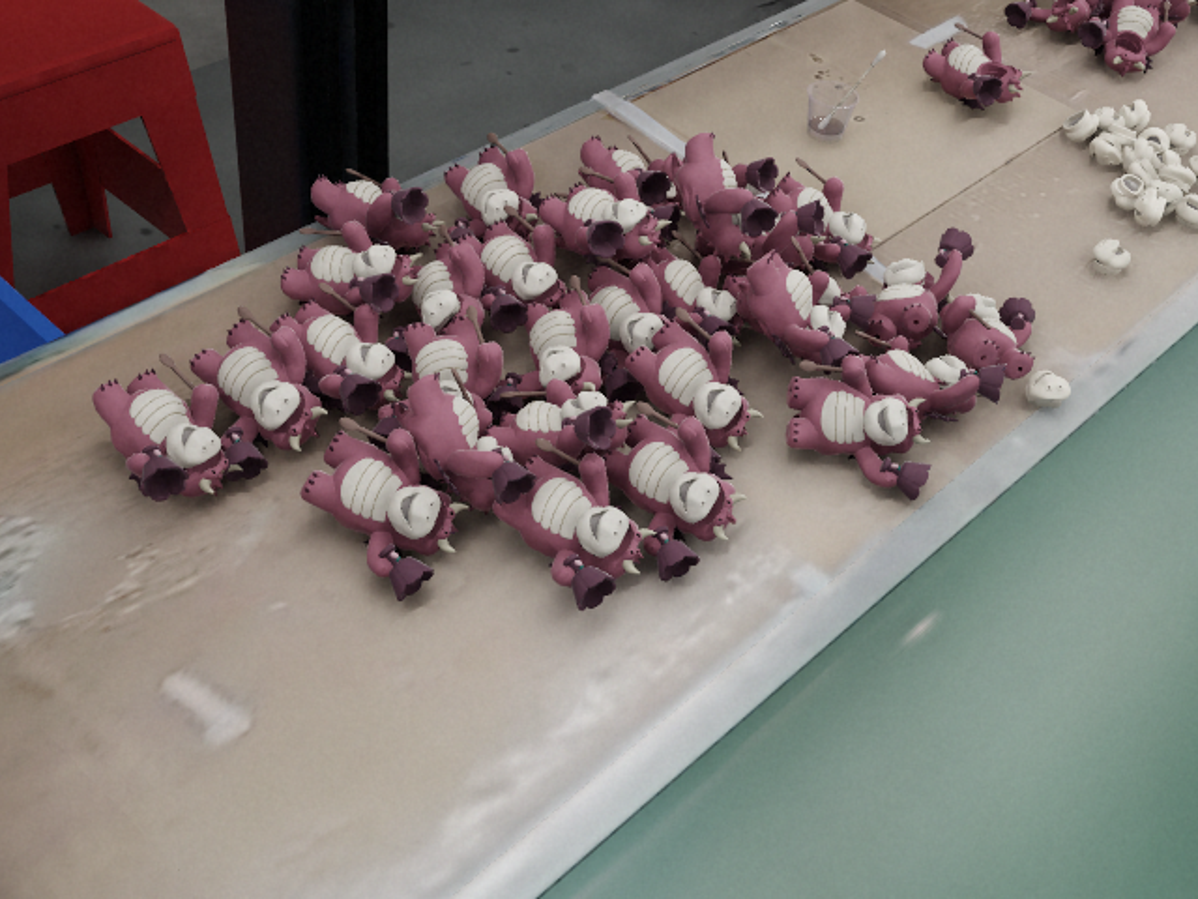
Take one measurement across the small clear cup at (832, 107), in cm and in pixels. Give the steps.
True size ≈ 4.6 cm
Edge pixels: (832, 81), (832, 144)
Apparent size = 144 − 81 = 63 px
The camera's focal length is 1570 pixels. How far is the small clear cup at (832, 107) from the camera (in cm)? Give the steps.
Depth = focal length × true size ÷ apparent size = 1570 × 4.6 ÷ 63 = 114.6 cm
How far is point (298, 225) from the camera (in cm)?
148.0
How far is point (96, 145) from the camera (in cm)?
200.8
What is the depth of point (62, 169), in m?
2.061
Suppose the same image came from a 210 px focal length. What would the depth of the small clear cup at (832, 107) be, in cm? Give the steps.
Depth = focal length × true size ÷ apparent size = 210 × 4.6 ÷ 63 = 15.3 cm
